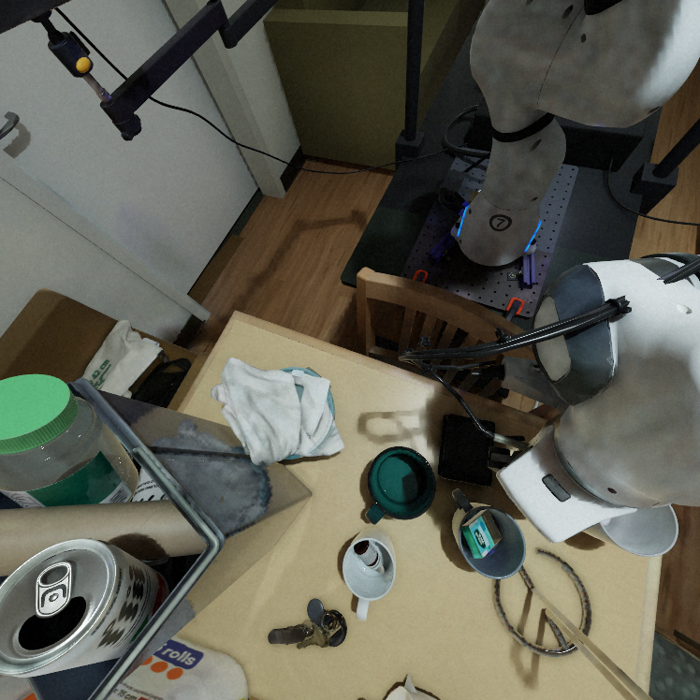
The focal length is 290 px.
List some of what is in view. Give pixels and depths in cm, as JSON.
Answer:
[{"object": "metal paper towel holder", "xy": [548, 651], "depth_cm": 41.4}, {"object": "white bag", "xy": [123, 361], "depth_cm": 90.3}, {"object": "dark mug", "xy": [403, 475], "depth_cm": 52.5}, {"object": "white cloth", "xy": [268, 438], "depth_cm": 45.2}]

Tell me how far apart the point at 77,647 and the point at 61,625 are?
2.6 centimetres

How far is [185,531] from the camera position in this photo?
250 mm

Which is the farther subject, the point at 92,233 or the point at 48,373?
the point at 92,233

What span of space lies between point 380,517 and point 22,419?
0.415 meters

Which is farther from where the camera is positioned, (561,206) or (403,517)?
(561,206)

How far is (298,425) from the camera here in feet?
1.613

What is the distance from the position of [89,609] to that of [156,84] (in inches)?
22.49

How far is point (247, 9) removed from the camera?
466 mm

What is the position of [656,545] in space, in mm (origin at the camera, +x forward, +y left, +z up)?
(362, -384, -245)

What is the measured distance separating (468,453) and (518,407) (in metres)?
0.926

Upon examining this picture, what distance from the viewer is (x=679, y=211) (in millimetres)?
1465

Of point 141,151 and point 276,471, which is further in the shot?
point 141,151

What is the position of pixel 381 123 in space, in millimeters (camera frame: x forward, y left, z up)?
(1544, -166, 1184)

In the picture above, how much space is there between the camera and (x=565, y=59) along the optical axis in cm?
33.6

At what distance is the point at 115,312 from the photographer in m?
1.194

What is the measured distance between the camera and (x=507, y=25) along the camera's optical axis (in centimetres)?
35.7

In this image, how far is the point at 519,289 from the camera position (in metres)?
0.649
